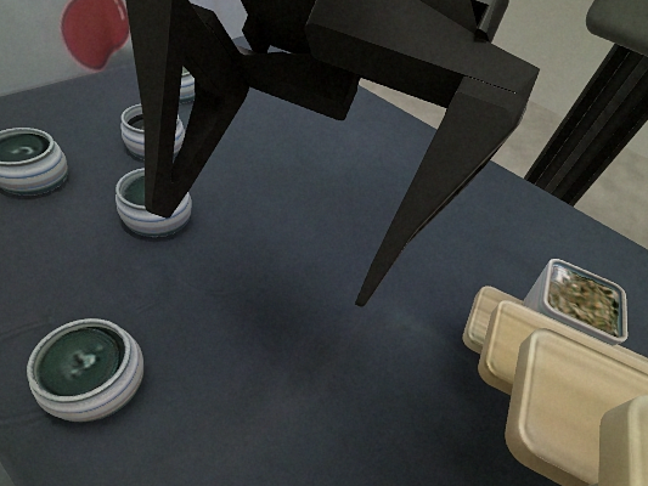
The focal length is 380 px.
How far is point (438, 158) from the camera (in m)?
0.116
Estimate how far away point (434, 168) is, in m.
0.117
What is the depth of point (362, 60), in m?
0.124
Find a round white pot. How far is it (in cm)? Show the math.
Pixel: (67, 377)
Edge pixels: (63, 325), (108, 415)
Size in the image = sqrt((108 - 63)^2 + (415 - 325)^2) = 101 px
Actual size: about 6.5 cm
Depth = focal length * actual size / size in the image = 380 * 6.5 / 101 = 24.5 cm
